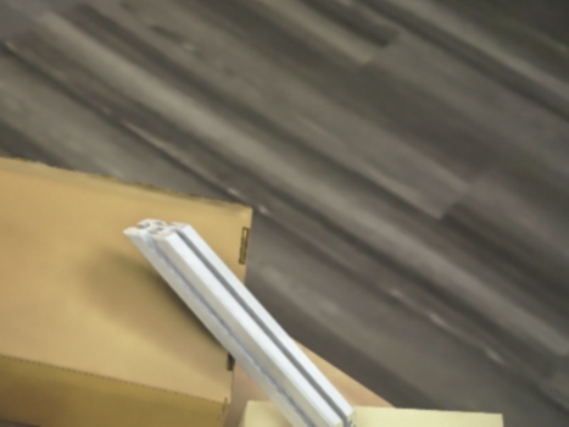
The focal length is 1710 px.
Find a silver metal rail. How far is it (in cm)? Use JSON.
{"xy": [306, 403], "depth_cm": 153.3}
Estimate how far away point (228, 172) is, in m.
3.167
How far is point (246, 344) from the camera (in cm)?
155.5
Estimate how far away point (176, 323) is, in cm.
158.6
